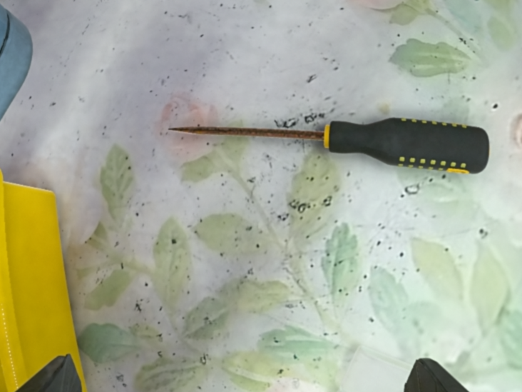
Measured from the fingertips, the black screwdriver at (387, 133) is 15.9 cm away.
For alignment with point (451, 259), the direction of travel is right.
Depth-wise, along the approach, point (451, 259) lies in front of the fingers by 11.2 cm.
